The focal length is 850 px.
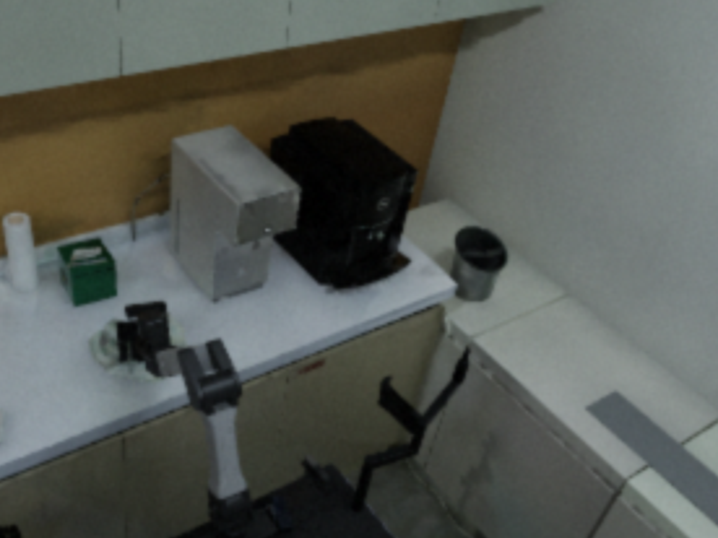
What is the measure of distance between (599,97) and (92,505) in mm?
1775

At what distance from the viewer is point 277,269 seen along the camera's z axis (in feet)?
7.939

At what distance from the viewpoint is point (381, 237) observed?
232.7 cm

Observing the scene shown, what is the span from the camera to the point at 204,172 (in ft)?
6.767

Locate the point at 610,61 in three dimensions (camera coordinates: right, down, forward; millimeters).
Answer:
(694, -574, 2418)

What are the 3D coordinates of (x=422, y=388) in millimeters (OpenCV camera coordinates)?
(206, 397, 2775)

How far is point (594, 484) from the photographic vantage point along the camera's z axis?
227.3 centimetres

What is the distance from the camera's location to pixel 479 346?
8.189 feet

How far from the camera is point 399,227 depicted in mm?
2437

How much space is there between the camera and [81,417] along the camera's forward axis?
6.189ft

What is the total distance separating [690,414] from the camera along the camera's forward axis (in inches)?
94.79

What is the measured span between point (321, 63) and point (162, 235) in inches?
26.99
